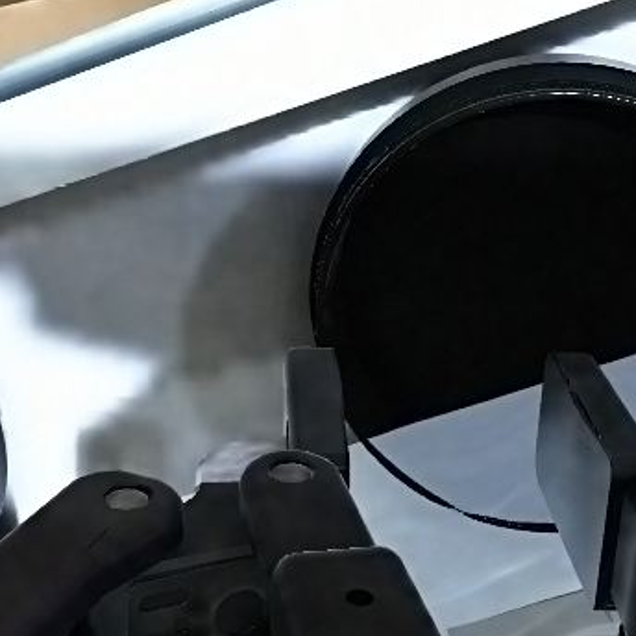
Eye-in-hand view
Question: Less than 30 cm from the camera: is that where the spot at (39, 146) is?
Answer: yep

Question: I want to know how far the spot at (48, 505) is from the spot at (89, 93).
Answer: approximately 8.9 cm

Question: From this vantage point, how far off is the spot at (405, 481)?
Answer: approximately 22.8 cm

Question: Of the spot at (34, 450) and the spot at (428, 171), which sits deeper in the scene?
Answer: the spot at (34, 450)

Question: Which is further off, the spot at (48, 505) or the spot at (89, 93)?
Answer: the spot at (89, 93)

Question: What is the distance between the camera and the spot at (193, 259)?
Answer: approximately 24.8 cm

